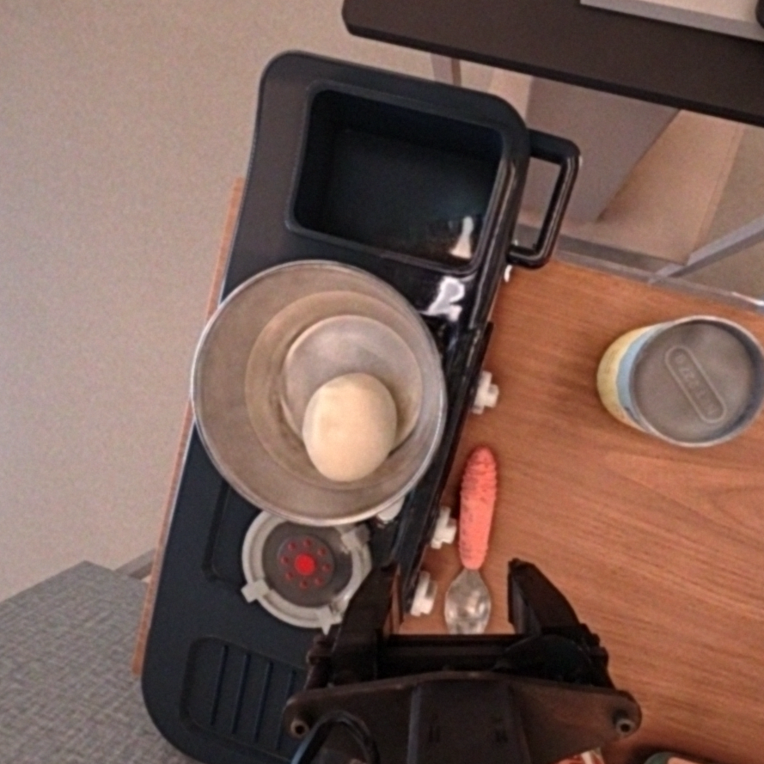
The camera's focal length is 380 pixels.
The gripper's remaining advance to be level with the spoon at (475, 493) is 8 centimeters.
The separation between the fingertips and point (400, 393) measures 10 centimeters.
To line up on the spoon at (475, 493), the camera view shows the gripper should go up.
Relative to my fingers, the spoon at (475, 493) is on my right.
